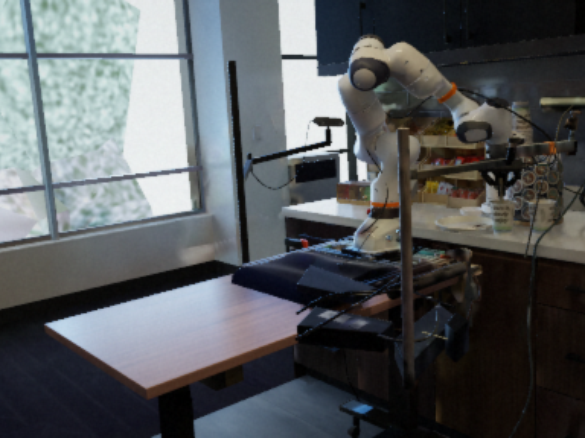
Work out how much farther point (358, 47) lies from the camera than point (156, 352) does.
Around 1.4 feet

Is point (261, 329) located more distant from the camera compared to point (495, 123)?
No

When you look at this photo, can you tell me which of the two, point (473, 70) or point (363, 268), is positioned farther away from the camera that took it?
Point (473, 70)

